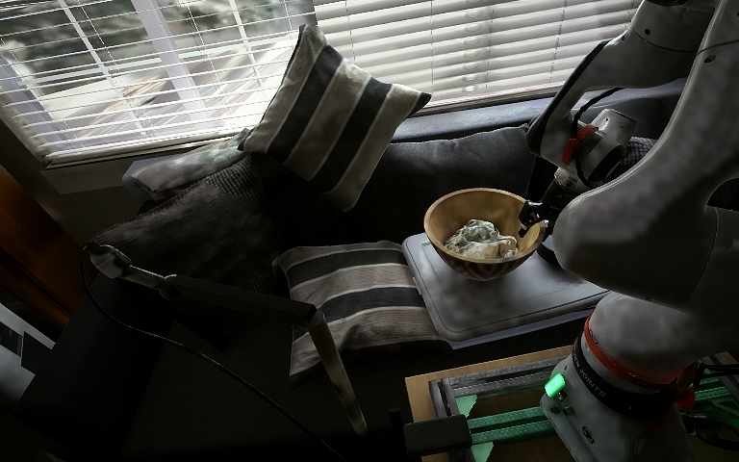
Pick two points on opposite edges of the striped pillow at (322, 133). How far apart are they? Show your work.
Physical size ≈ 37.0 cm
Opposite edges: (298, 175), (361, 69)
Size in the image = √((361 - 298)² + (175 - 69)²) = 123 px
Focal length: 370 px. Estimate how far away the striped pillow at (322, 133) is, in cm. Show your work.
Distance from the camera = focal length × physical size / size in the image = 370 × 37.0 / 123 = 111.3 cm
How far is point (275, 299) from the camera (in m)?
0.444
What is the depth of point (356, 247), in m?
1.198
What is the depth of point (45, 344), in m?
1.227
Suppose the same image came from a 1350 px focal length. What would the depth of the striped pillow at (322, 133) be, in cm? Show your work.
Distance from the camera = focal length × physical size / size in the image = 1350 × 37.0 / 123 = 406.1 cm
